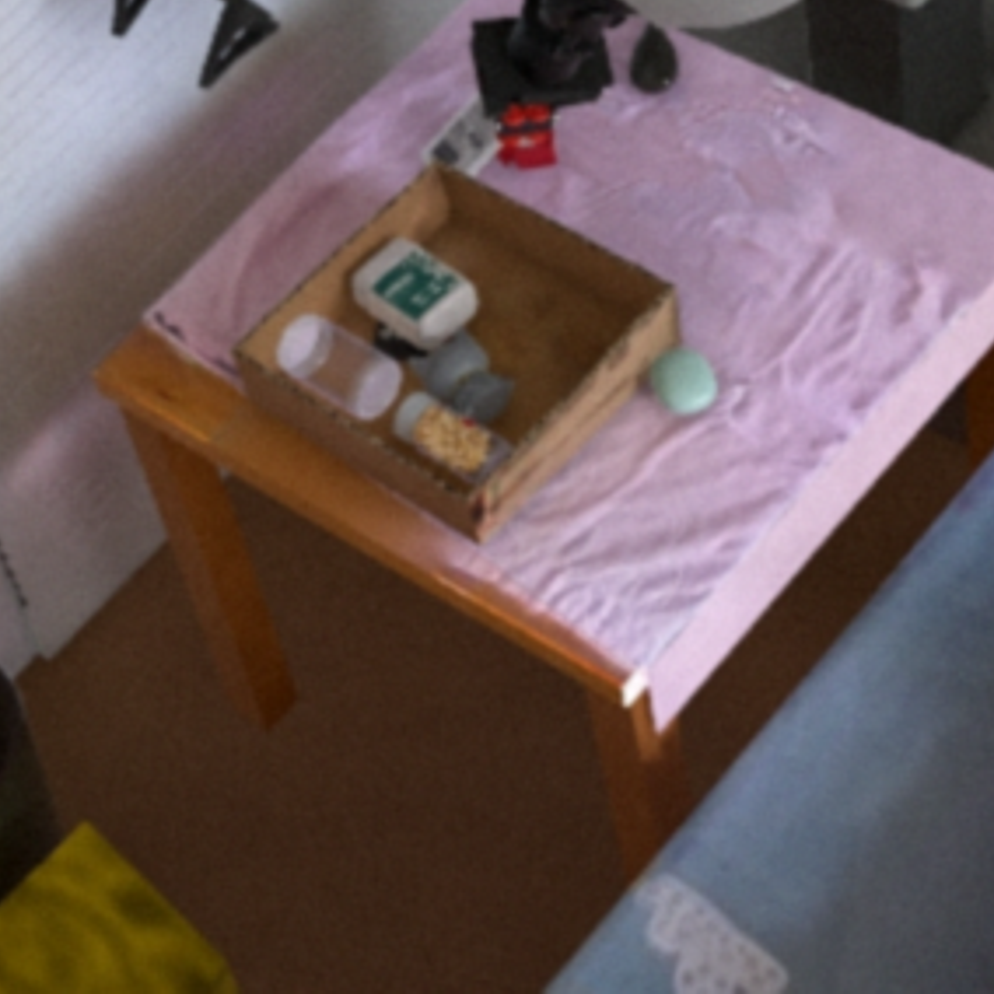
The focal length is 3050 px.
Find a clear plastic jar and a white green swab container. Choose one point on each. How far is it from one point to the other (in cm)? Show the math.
Clear plastic jar: at (372, 386), depth ≈ 239.9 cm
White green swab container: at (404, 306), depth ≈ 242.6 cm
Gap in the image plane ≈ 6.9 cm
Depth gap = 242.6 − 239.9 = 2.7 cm
Straight-line distance = √(gap in the image plane² + depth gap²) = √(6.9² + 2.7²) = 7.4 cm
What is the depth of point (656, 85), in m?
2.579
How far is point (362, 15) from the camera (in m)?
2.939
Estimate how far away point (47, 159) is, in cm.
267.7
